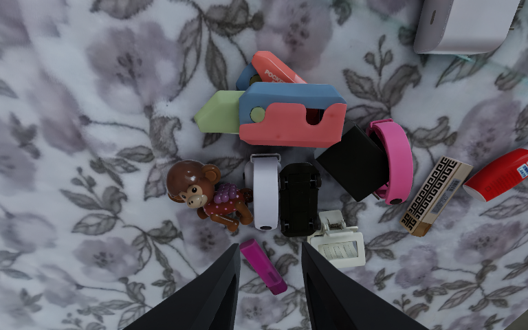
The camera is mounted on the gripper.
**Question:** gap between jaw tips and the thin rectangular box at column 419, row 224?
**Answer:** approx 17.6cm

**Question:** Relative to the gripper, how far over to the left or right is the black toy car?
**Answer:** Should be 2.1cm to the right.

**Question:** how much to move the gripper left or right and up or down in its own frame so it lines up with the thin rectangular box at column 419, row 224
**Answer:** Go 14.8cm to the right and 4.0cm down.

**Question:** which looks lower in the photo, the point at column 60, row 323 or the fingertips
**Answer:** In the photo, the point at column 60, row 323 appears lower than the fingertips.

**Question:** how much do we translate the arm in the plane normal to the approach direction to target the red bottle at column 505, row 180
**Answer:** 21.3cm to the right and 0.7cm up.

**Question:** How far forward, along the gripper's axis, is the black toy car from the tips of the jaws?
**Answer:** Something like 7.2cm.

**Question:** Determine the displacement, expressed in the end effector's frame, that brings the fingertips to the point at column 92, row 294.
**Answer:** Move the gripper 22.0cm to the left, 15.6cm down and 10.0cm forward.

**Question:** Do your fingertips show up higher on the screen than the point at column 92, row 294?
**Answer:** Yes.

